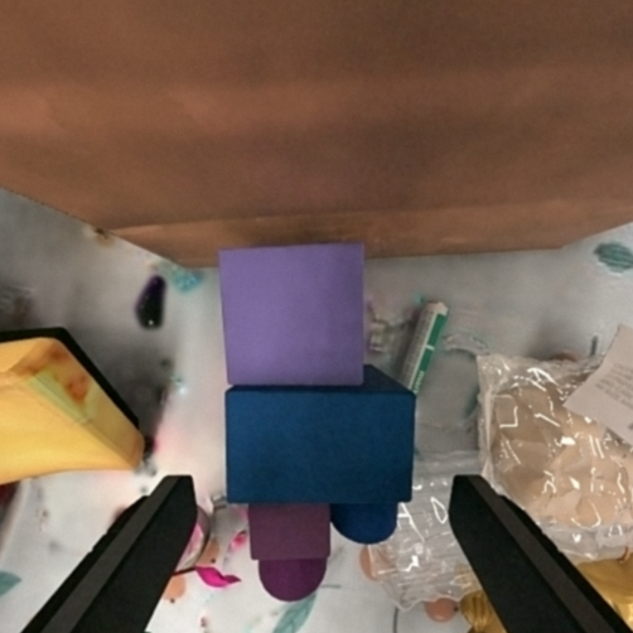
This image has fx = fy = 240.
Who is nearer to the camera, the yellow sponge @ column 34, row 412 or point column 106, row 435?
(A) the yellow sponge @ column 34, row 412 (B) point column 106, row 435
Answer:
A
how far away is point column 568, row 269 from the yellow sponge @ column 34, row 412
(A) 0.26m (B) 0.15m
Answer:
A
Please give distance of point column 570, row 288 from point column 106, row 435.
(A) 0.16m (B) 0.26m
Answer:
B
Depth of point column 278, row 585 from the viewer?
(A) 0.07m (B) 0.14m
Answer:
A
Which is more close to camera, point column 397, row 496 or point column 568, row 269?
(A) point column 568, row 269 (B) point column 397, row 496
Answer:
B
